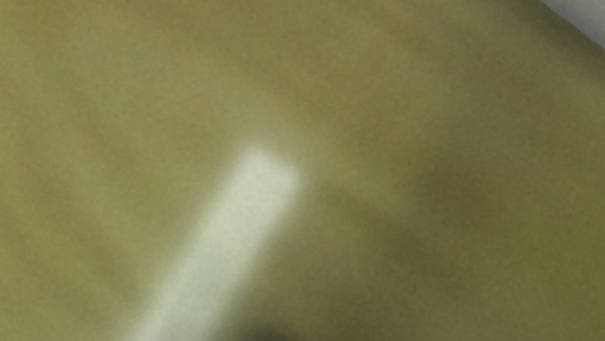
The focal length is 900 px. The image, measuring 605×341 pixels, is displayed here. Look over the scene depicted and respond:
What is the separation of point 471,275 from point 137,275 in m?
0.056

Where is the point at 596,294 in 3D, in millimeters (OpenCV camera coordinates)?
(49, 21, 153)

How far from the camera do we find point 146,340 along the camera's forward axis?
14.8 cm

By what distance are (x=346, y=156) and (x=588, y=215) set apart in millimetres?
42

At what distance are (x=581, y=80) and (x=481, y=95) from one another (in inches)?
0.69

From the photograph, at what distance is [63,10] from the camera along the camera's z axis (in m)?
0.154

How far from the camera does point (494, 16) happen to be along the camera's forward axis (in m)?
0.158

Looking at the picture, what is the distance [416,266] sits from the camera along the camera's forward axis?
0.152m

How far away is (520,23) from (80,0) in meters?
0.077

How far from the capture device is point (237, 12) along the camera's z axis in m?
0.156

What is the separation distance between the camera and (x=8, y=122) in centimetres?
15.1

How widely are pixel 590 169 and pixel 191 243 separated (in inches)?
2.72

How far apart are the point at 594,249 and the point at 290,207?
2.04 inches

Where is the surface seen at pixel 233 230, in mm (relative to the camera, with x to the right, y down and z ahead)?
(-12, 10, 151)

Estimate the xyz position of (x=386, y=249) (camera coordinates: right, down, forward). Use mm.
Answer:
(14, 13, 152)

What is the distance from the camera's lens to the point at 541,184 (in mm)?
155

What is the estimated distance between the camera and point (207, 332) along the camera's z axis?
0.148 meters

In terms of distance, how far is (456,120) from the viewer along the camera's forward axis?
155mm
